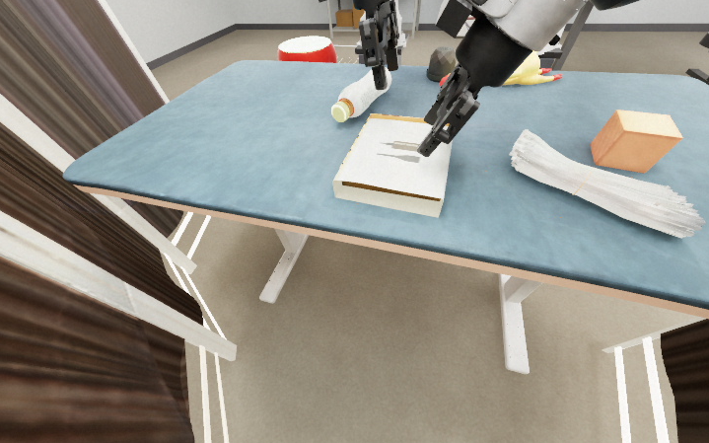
the spot at pixel (136, 272) further from lens than the spot at pixel (613, 138)
Return a boolean. -> true
Quick one: the spot at pixel (419, 248) or the spot at pixel (172, 426), which is farther out from the camera? Tell me briefly. -> My answer is the spot at pixel (172, 426).
what is distance between the spot at pixel (419, 248) and the spot at pixel (14, 344)
Tell me briefly. -> My estimate is 60.5 centimeters.
Under 20 centimeters from the camera, the spot at pixel (238, 173)? Return a boolean. -> false
Can you tell how far the spot at pixel (492, 254) is from the camera? Tell me briefly. -> 32.9 centimeters.
Distance, the spot at pixel (492, 254) to the spot at pixel (613, 138)? Tell me briefly. -> 31.1 centimeters or so.
What distance separates the spot at pixel (14, 344) from the camera? Tell me briefly. -> The depth is 35.9 centimeters.
